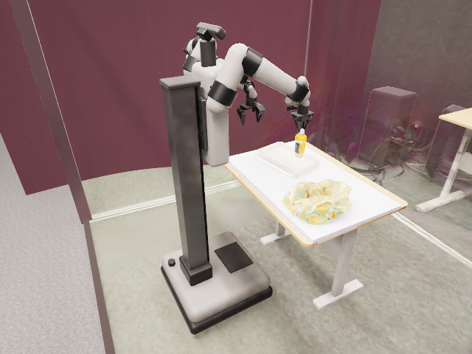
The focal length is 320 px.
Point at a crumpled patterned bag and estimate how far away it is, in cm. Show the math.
Pixel: (333, 199)
Edge pixels: (282, 202), (350, 202)
Size in the image = 350 − 282 = 68 px
True size ≈ 29.3 cm
Depth = focal length × true size ÷ size in the image = 320 × 29.3 ÷ 68 = 137.9 cm
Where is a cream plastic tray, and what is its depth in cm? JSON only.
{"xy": [280, 158], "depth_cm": 185.5}
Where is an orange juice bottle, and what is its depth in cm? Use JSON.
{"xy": [300, 150], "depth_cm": 169.8}
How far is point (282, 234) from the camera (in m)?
2.258
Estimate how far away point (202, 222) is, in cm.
154.8
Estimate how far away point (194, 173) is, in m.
1.398
